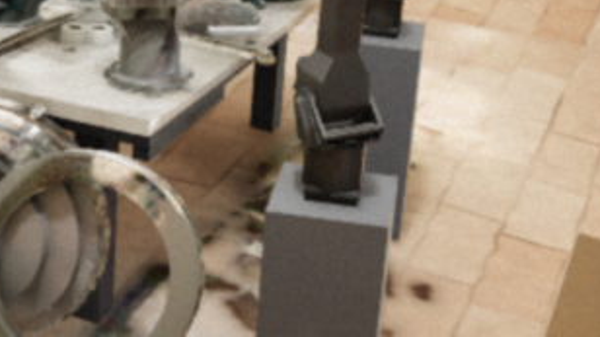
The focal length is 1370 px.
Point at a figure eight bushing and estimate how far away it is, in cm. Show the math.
Position in the image: (80, 30)
Edges: (60, 35), (112, 35)
Apparent span = 112 - 60 = 52 px
Physical span ~ 7.6 cm
Depth = focal length * physical span / apparent span = 1370 * 7.6 / 52 = 200.2 cm
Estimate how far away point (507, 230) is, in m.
2.319
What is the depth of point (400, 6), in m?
2.142
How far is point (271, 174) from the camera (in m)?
2.380
